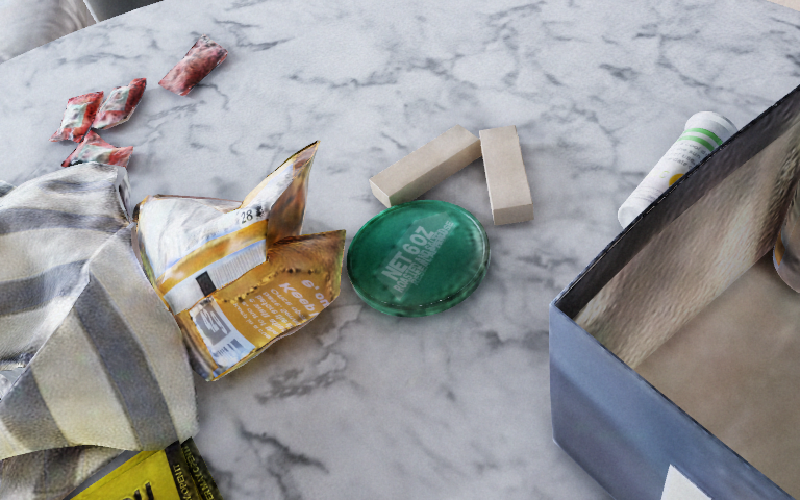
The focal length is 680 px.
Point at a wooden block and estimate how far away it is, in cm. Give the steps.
Location: (435, 164)
Endpoints: (377, 198), (476, 136)
Apparent span = sqrt((476 - 377)^2 + (198 - 136)^2) = 117 px
Actual span: about 7.9 cm
Depth = focal length * actual span / apparent span = 680 * 7.9 / 117 = 45.9 cm
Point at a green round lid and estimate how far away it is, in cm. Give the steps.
Location: (432, 253)
Endpoints: (349, 276), (488, 241)
Apparent span = sqrt((488 - 349)^2 + (276 - 241)^2) = 143 px
Actual span: about 8.6 cm
Depth = focal length * actual span / apparent span = 680 * 8.6 / 143 = 40.9 cm
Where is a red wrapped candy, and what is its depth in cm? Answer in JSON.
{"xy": [186, 80], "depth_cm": 58.3}
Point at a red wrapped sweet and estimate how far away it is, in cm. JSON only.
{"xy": [75, 118], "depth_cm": 57.9}
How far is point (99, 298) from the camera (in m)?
0.357
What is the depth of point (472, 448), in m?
0.334
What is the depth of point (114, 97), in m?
0.583
